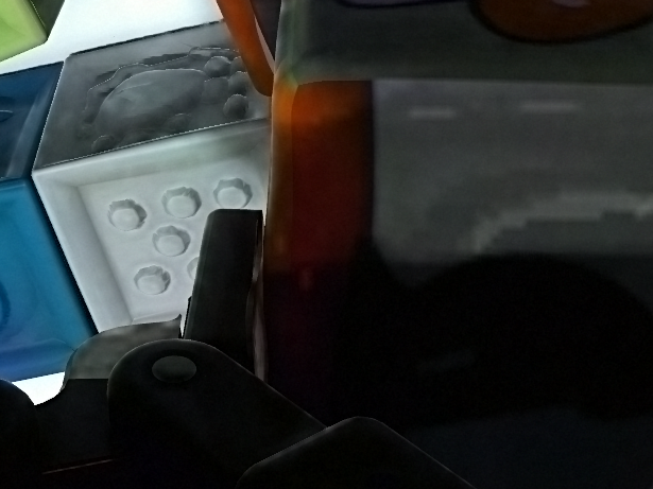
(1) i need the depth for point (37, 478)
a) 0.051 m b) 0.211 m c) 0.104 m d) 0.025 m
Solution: c)
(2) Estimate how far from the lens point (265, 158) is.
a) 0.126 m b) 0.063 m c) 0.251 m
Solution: c)
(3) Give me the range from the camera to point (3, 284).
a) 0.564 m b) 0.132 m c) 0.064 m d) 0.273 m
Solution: d)
